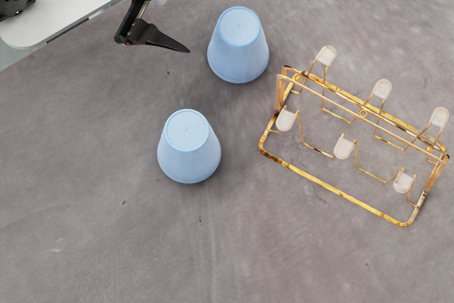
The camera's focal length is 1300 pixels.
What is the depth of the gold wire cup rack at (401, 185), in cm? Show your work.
Physical size ≈ 23.9 cm
Opposite edges: (275, 89), (438, 175)
Apparent size = sqrt((438 - 275)^2 + (175 - 89)^2) = 184 px
Distance from the camera = focal length * physical size / apparent size = 1300 * 23.9 / 184 = 168.9 cm
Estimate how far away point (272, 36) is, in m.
1.785
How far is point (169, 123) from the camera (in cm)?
162.3
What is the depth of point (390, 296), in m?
1.693
